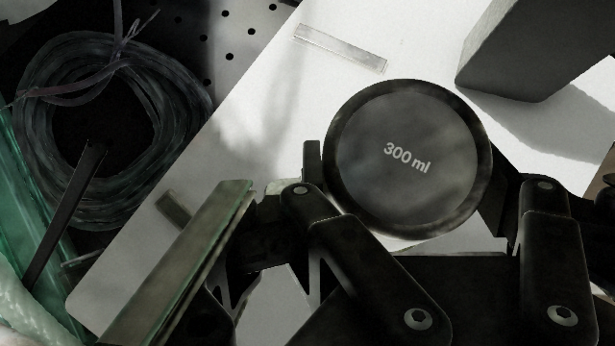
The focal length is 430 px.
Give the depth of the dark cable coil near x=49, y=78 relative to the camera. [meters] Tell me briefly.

Around 0.303 m.

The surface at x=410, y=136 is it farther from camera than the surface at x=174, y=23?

no

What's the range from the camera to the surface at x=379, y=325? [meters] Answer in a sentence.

It's about 0.078 m away.

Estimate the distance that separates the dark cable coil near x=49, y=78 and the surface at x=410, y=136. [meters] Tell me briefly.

Around 0.271 m.

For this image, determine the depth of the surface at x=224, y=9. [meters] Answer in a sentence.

That's 0.327 m.

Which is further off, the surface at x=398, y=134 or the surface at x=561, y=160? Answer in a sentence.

That's the surface at x=561, y=160.

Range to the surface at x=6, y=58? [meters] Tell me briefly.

Maybe 0.324 m.

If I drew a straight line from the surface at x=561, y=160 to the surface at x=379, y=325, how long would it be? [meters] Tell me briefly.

0.219 m or so.

